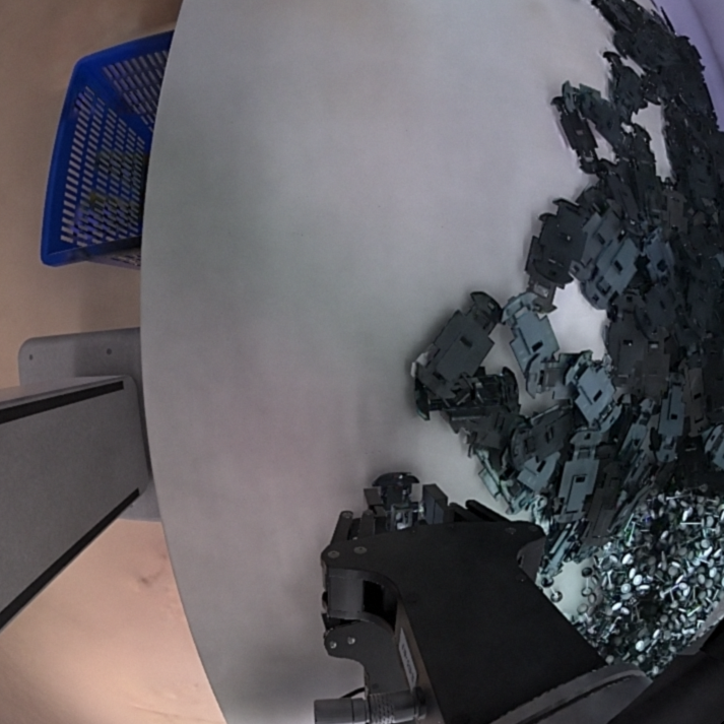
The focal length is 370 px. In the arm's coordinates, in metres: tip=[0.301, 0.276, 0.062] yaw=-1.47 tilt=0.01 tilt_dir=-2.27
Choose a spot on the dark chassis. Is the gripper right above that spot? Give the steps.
Dark chassis: at (457, 326)
Going straight down, the gripper lands at: (392, 488)
Offset right in the picture ≈ 0.034 m
Offset up in the picture ≈ 0.094 m
Picture right, in the arm's axes = (cos(yaw), sin(yaw)) = (cos(-1.47), sin(-1.47)) = (0.101, -0.995)
Picture up, in the arm's axes = (-sin(yaw), cos(yaw)) = (0.995, 0.101)
Move = offset right × picture right + offset up × picture up = 0.034 × (0.101, -0.995) + 0.094 × (0.995, 0.101) = (0.097, -0.024) m
Target = tip + move = (0.301, 0.276) + (0.097, -0.024) = (0.398, 0.252) m
Distance to move = √(0.097² + (-0.024)²) = 0.100 m
Lined up (within 0.02 m)? 0.100 ≥ 0.02, so no
